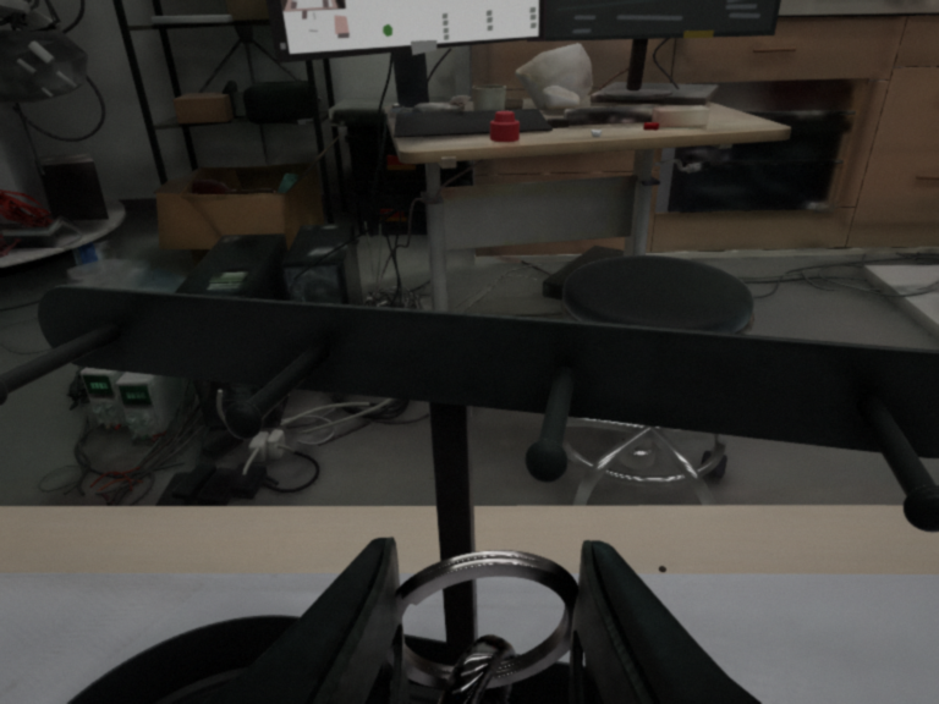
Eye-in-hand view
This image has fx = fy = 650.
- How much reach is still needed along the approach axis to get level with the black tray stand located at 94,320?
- 0.097 meters.
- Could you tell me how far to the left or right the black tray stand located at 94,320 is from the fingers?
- 0.112 meters to the left.
